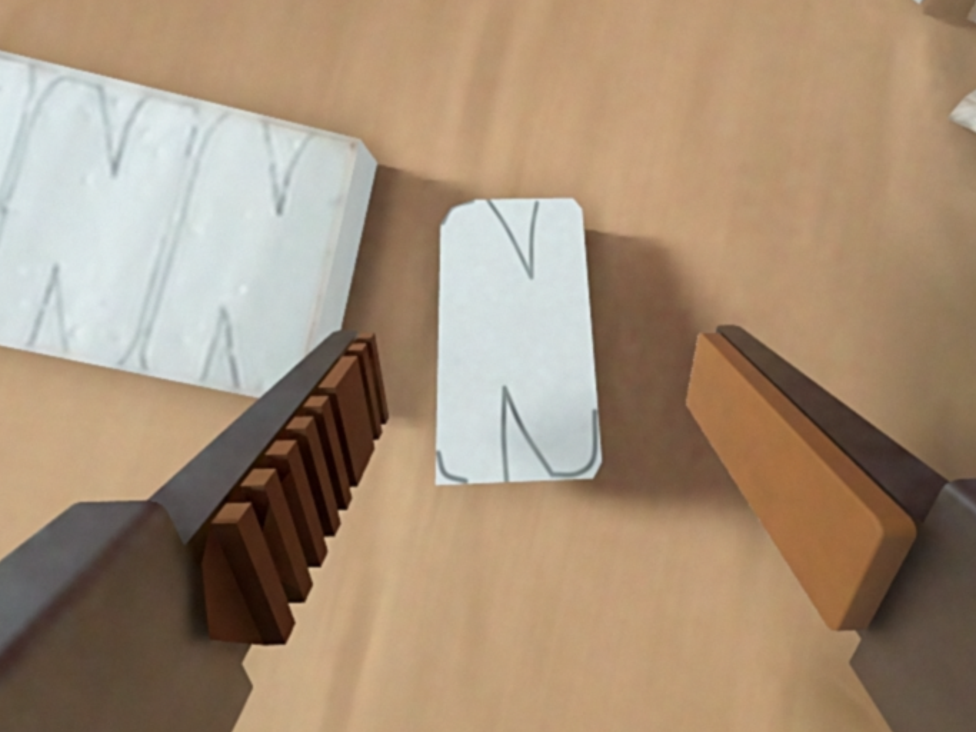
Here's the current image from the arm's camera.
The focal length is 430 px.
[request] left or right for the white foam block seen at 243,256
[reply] left
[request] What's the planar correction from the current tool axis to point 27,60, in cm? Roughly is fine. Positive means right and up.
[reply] -11, 5
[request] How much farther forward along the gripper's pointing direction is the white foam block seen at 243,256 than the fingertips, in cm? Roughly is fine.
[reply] 4
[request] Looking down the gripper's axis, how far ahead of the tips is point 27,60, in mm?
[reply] 57
